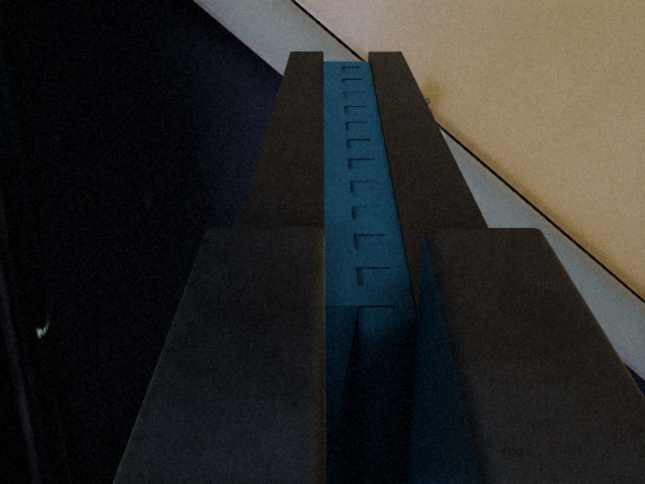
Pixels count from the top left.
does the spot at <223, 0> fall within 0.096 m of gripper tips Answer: no
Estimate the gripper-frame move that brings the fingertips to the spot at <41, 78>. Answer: 0.104 m left, 0.054 m down, 0.190 m forward
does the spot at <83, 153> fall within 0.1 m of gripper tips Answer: no
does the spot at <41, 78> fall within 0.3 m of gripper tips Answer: yes
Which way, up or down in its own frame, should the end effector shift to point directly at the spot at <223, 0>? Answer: down
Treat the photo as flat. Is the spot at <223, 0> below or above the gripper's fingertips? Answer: above
